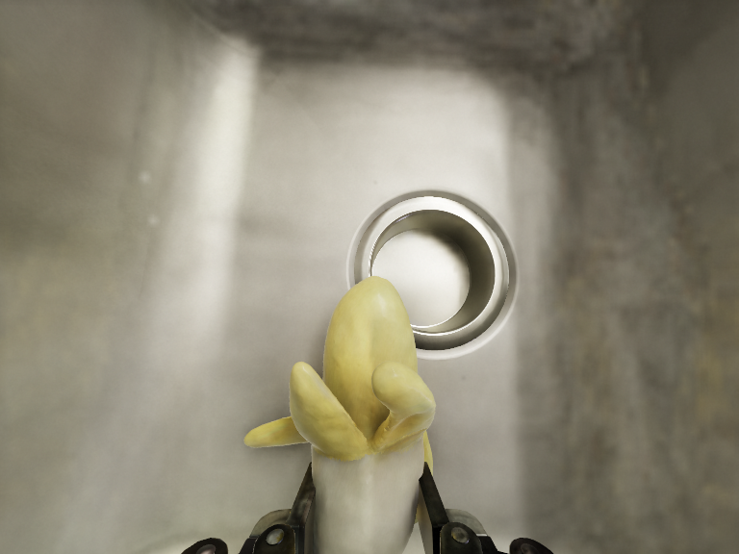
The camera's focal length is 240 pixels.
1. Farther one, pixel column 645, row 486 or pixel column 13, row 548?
Of pixel column 645, row 486 and pixel column 13, row 548, the more remote from the camera is pixel column 645, row 486.
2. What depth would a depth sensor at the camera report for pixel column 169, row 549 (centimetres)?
The camera is separated from pixel column 169, row 549 by 13.6 centimeters.
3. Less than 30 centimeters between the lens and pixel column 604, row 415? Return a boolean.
true
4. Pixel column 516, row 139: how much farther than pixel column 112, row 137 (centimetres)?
The depth of pixel column 516, row 139 exceeds that of pixel column 112, row 137 by 6.9 centimeters.
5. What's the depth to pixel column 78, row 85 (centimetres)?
The camera sees pixel column 78, row 85 at a depth of 10.3 centimeters.
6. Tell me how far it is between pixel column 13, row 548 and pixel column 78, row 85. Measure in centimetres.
Measured in 3D, the distance from pixel column 13, row 548 to pixel column 78, row 85 is 18.4 centimeters.
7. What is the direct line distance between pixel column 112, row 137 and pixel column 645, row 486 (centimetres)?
The segment joining pixel column 112, row 137 and pixel column 645, row 486 has a length of 33.2 centimeters.
